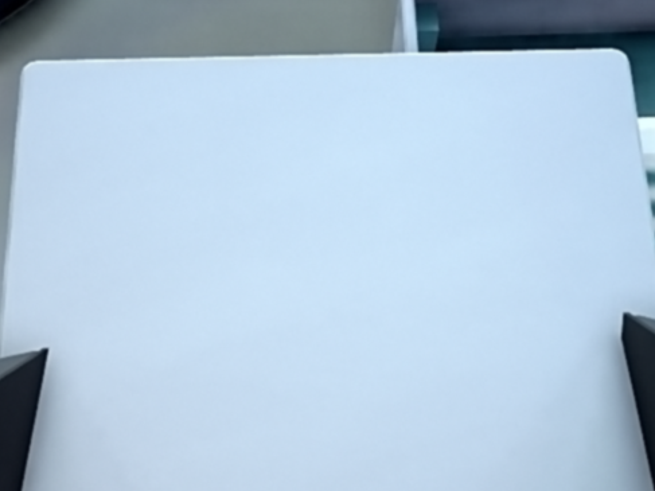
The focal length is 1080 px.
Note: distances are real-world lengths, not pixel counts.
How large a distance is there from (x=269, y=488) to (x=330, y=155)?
0.041m

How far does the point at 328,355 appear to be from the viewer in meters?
0.125

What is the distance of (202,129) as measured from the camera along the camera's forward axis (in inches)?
5.27

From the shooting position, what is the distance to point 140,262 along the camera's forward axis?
128 mm

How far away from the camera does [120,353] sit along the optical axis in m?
0.124

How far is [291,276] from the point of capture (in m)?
0.128

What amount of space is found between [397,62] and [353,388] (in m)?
0.042

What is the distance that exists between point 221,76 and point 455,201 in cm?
3.4

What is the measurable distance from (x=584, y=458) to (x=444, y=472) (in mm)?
16

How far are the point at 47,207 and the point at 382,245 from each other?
41 millimetres

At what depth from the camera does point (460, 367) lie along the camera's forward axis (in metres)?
0.124

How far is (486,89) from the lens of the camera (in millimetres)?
136

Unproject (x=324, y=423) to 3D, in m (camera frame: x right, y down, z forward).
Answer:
(0.000, 0.020, 0.122)

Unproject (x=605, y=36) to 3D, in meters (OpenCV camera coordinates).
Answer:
(0.043, -0.032, 0.165)

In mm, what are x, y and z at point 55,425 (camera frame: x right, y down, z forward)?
(-30, 20, 121)

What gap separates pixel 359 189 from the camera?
0.432ft

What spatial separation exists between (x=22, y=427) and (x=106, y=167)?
3.3 centimetres

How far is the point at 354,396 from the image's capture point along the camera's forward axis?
4.85 inches
